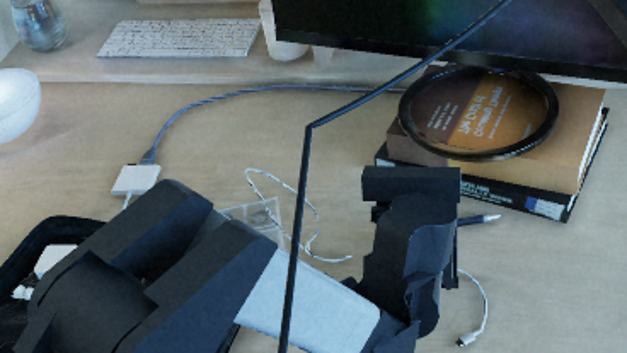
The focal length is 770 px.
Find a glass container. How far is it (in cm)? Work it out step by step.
Position in the image: (38, 29)
Opposite edges: (15, 28), (66, 11)
Size in the image = √((66 - 15)² + (28 - 11)²) = 54 px
Actual size ≈ 9.0 cm
Depth = focal length × actual size / size in the image = 770 × 9.0 / 54 = 128.3 cm
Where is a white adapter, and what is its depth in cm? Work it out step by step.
Position in the image: (126, 181)
Opposite edges: (116, 194), (152, 165)
Size in the image = √((152 - 116)² + (194 - 165)²) = 46 px
Actual size ≈ 6.5 cm
Depth = focal length × actual size / size in the image = 770 × 6.5 / 46 = 108.8 cm
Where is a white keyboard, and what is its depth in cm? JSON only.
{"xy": [225, 34], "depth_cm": 132.5}
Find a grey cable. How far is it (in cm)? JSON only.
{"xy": [149, 157], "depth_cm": 111.6}
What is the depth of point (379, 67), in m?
1.20
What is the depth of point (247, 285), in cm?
44.7
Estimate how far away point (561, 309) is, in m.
0.82
